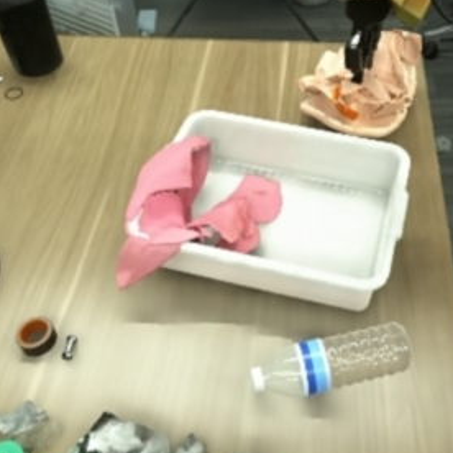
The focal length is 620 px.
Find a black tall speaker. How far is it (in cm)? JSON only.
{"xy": [28, 56], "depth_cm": 117.0}
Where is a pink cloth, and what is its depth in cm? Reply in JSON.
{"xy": [240, 235], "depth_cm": 89.2}
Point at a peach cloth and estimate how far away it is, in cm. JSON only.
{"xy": [393, 53], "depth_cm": 110.9}
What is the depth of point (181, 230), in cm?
83.0
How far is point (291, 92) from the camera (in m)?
1.194
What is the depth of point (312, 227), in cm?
96.1
